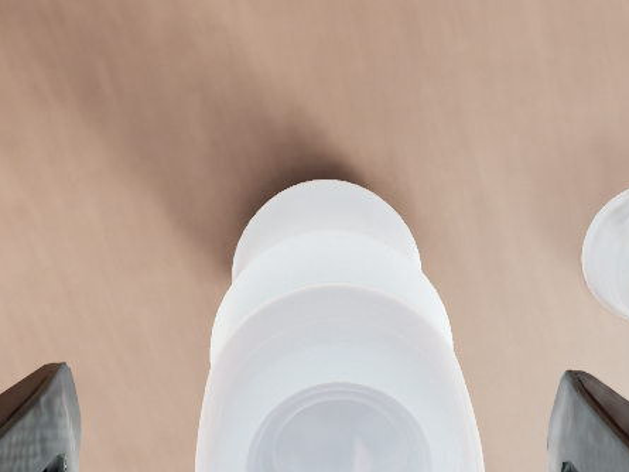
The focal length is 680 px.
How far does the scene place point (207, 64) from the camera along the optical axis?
19.5 centimetres

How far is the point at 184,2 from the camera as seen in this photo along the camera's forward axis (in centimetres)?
19.1

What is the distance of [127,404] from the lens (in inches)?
8.74

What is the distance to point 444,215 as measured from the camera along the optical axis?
206 mm

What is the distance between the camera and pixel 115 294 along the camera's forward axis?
21.3cm

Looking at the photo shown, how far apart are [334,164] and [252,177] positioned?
0.082 ft

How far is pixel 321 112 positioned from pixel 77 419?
0.400 feet

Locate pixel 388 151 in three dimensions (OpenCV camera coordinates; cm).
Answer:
(2.2, -2.5, 20.2)

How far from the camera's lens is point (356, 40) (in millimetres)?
193

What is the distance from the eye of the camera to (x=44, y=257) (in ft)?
0.688

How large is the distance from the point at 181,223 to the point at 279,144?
38 mm

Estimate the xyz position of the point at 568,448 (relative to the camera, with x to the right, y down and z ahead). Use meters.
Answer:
(0.033, 0.028, 0.090)

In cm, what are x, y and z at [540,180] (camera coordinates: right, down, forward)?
(6.8, -1.7, 20.4)

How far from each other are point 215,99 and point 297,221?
55mm

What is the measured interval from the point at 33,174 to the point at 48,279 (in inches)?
1.28

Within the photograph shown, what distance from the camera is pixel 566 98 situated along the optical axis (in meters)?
0.198

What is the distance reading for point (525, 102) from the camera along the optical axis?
0.649ft
